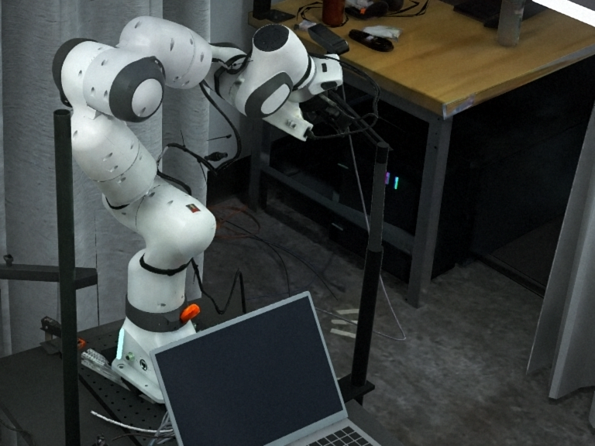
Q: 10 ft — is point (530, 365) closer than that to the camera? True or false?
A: False
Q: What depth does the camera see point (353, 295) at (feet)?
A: 16.1 ft.
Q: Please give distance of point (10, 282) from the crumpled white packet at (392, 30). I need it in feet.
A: I get 6.7 ft.
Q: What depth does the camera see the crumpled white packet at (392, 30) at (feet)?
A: It's about 16.1 ft away.
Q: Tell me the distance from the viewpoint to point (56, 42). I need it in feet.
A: 9.7 ft, roughly.
